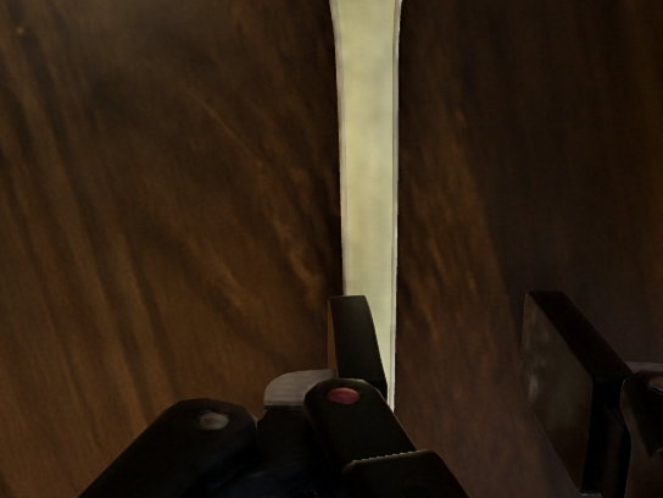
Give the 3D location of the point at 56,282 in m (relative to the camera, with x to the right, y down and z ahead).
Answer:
(-0.060, 0.007, 0.185)

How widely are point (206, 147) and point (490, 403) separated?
0.281 ft

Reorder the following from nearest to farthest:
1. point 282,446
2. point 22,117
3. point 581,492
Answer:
point 282,446, point 581,492, point 22,117

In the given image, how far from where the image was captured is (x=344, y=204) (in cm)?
17.9

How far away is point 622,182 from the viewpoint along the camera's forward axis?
193 mm

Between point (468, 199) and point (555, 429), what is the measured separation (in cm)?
5.7

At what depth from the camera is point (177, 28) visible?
0.585 feet

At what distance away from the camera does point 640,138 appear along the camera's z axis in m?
0.192

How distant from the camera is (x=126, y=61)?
178mm

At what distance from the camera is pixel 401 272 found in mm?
192

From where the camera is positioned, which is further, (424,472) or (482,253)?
(482,253)

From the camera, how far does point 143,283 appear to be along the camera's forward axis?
18.7 cm

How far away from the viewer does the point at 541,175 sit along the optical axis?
191 millimetres

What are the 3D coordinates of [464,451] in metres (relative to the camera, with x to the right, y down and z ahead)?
(0.030, 0.046, 0.200)

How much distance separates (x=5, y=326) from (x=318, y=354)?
6.9 centimetres

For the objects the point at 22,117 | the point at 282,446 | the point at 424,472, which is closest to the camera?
the point at 424,472

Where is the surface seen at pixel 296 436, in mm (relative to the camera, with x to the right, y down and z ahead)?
(-5, 27, 124)

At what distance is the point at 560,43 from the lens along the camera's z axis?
186mm

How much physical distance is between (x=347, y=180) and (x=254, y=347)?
43 mm

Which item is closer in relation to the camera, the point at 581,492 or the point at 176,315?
the point at 581,492

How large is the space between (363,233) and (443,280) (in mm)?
24

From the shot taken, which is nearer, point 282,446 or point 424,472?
point 424,472

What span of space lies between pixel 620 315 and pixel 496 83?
5.9 centimetres
